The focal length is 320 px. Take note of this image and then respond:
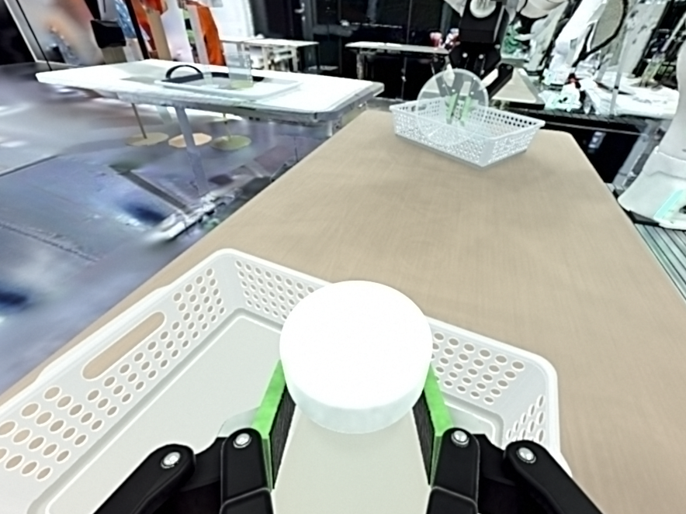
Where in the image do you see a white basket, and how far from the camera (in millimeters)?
[219, 363], 304 millimeters

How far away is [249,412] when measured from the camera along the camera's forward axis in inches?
4.85

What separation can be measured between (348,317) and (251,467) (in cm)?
5.3

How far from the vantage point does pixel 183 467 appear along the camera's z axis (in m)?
0.097

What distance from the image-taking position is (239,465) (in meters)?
0.096

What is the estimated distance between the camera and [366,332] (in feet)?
0.380

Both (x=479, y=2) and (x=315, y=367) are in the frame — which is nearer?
(x=315, y=367)

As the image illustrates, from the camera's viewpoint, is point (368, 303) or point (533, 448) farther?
point (368, 303)

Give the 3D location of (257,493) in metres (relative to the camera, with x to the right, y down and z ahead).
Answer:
(-0.020, 0.059, 0.085)

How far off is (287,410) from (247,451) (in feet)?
0.109

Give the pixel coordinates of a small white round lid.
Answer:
[361,350]

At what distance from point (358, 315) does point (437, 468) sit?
0.176 ft

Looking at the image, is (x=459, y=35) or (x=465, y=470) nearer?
(x=465, y=470)

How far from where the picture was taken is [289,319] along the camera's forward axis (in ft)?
0.398

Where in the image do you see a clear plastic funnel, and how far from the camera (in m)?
(440, 128), 0.468 m

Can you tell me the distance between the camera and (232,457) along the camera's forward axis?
0.099 metres

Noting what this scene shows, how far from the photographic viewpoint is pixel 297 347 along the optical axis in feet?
0.368

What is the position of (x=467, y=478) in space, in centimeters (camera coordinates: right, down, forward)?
(3.6, 6.1, 8.8)

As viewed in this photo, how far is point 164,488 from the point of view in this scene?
0.092 metres

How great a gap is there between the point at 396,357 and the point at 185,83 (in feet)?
5.052
